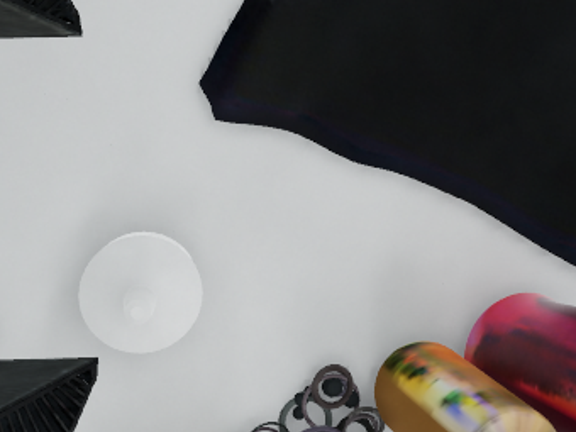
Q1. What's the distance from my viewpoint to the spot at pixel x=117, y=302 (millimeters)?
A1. 295

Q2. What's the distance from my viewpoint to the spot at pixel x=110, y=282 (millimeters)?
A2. 300

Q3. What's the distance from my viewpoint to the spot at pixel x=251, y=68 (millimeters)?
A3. 349

